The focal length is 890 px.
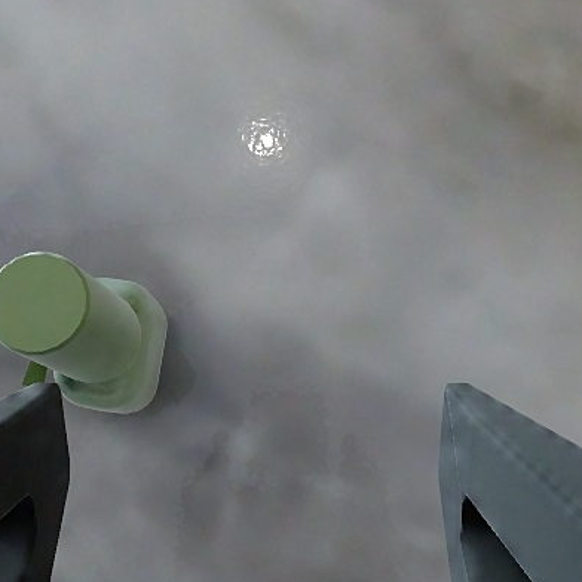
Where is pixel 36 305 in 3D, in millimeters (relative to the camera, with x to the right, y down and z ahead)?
(-44, 2, 154)

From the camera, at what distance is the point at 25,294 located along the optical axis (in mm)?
154

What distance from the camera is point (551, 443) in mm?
80

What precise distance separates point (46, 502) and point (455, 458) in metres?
0.047

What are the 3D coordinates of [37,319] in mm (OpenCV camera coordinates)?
(-44, 5, 154)

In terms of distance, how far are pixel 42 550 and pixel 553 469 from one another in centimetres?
5.9

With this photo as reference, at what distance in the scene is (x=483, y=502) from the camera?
88 millimetres

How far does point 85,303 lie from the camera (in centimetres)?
15.4

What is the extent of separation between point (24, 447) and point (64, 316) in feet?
0.202

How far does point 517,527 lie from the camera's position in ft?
0.253

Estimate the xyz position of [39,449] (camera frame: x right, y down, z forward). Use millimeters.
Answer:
(-28, 18, 100)

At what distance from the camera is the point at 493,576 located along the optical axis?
0.312ft

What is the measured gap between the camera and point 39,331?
153mm

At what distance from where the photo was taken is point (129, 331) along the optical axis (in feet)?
0.615

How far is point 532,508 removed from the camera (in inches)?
2.87

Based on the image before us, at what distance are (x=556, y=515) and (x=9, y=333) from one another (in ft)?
0.362

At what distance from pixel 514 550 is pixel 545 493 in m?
0.011
